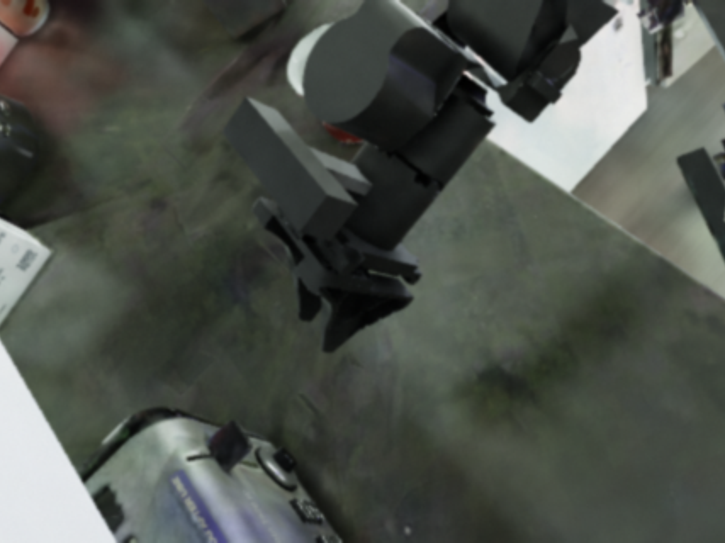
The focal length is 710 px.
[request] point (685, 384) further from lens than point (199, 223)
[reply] no
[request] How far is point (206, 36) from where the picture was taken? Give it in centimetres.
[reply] 96.8 cm
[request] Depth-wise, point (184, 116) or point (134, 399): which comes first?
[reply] point (134, 399)
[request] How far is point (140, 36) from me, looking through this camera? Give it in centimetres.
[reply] 102.3 cm
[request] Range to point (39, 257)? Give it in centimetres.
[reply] 92.4 cm
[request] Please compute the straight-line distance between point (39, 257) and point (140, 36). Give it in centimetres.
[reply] 34.6 cm
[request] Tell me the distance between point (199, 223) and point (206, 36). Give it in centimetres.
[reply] 28.5 cm
